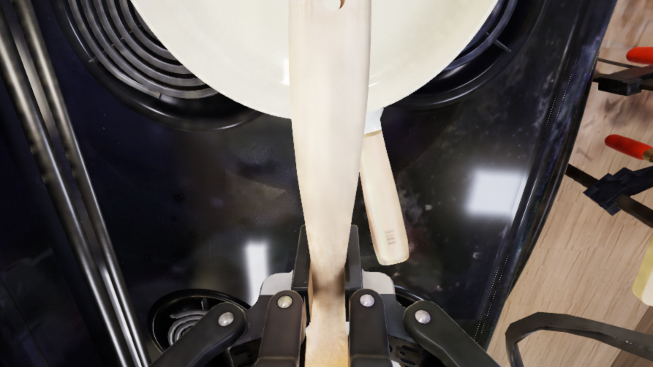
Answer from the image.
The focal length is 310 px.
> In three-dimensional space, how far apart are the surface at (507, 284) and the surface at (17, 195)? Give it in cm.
Roughly 59.4 cm.
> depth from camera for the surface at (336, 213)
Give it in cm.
Roughly 10.4 cm.
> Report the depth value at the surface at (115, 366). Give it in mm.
Roughly 517 mm.
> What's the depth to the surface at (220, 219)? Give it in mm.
Roughly 387 mm.
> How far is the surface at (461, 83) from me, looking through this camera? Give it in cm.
Roughly 29.3 cm.
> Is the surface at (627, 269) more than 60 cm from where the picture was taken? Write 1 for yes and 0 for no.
1
